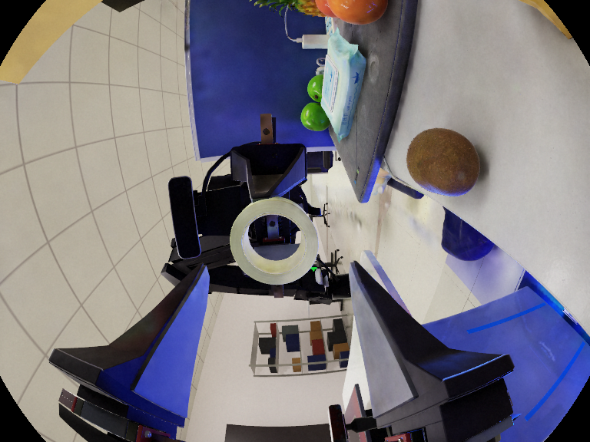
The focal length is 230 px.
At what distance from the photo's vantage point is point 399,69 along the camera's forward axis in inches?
8.68

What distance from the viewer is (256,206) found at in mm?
110

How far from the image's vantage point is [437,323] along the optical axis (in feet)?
1.422

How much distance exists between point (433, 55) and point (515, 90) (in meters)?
0.116

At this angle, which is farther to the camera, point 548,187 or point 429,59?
point 429,59

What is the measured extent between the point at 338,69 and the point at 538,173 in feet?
1.180

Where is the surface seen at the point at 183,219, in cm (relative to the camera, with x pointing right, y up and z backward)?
(-9.8, 0.2, -18.8)

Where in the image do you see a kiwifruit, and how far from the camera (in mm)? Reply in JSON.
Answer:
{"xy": [451, 162], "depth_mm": 137}

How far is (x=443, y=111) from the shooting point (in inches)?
7.08

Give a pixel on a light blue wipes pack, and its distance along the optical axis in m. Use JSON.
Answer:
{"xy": [347, 66], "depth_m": 0.305}

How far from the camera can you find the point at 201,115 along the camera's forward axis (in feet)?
1.943

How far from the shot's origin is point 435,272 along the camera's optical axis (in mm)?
1282

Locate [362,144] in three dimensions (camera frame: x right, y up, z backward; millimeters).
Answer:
(123, 138, -387)

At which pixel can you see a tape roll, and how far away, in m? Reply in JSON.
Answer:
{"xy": [309, 244], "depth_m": 0.115}

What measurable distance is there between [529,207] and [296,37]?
675 millimetres

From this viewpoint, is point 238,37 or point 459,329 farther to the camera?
point 238,37

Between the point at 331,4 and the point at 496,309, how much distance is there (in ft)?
2.424

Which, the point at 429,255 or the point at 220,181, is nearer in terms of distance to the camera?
the point at 220,181

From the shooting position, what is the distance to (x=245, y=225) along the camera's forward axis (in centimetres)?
11.2

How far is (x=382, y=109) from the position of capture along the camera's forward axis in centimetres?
27.9
